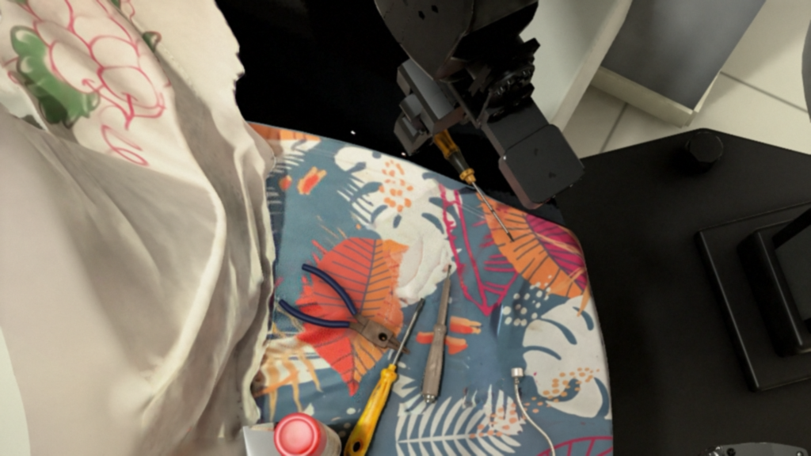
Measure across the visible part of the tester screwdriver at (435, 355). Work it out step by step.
Actual span ≈ 11.8 cm
Edge pixels: (426, 402), (450, 280)
Span in the image = √((450 − 426)² + (402 − 280)²) = 124 px
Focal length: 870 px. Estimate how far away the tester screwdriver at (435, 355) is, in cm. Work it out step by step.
Depth = focal length × actual span ÷ span in the image = 870 × 11.8 ÷ 124 = 82.8 cm
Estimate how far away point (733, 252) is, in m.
1.30
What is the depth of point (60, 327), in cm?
63.3
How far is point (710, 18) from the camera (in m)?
1.37
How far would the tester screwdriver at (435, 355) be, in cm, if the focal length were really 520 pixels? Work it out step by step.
Depth = focal length × actual span ÷ span in the image = 520 × 11.8 ÷ 124 = 49.5 cm
